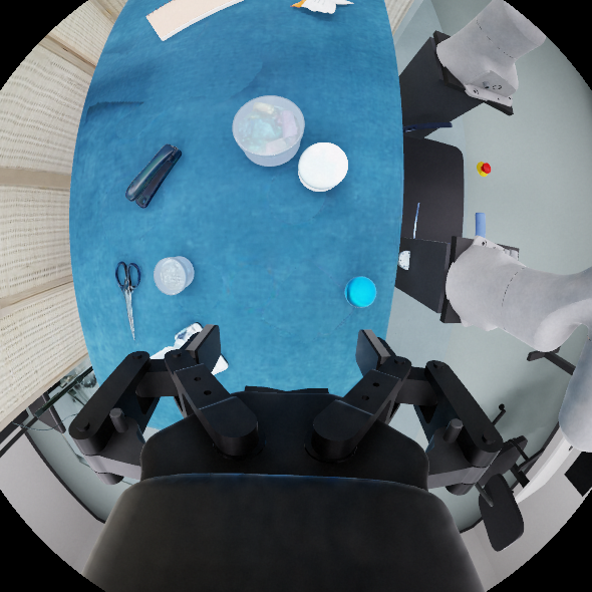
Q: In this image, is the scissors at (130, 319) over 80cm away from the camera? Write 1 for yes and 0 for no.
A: 0
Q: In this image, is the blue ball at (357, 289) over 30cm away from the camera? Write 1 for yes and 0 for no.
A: 1
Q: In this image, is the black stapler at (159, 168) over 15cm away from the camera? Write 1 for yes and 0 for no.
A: 1
